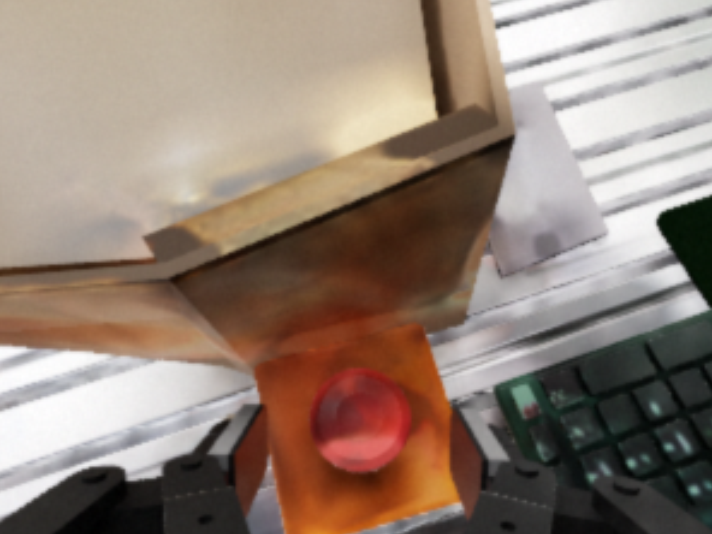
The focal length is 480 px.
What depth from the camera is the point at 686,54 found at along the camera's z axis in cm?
34.4

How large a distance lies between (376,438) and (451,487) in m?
0.041

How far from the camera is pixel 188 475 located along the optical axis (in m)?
0.098

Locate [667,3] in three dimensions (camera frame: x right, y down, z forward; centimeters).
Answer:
(22.4, -18.5, 36.6)

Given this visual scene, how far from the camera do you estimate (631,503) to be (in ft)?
0.292

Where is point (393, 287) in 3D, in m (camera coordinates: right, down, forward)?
(0.014, 0.010, 0.181)

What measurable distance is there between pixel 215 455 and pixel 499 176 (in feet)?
0.345

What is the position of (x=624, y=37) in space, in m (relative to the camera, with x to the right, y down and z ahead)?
(0.194, -0.162, 0.365)

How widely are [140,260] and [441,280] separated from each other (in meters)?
0.112

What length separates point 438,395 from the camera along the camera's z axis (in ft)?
0.579

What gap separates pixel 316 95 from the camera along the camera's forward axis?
0.524 feet

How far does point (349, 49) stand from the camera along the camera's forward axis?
0.552 feet

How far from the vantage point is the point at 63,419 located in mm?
239

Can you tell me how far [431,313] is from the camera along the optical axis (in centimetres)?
22.7

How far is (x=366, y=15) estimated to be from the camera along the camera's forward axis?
6.90 inches

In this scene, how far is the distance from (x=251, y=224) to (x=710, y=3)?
0.415m
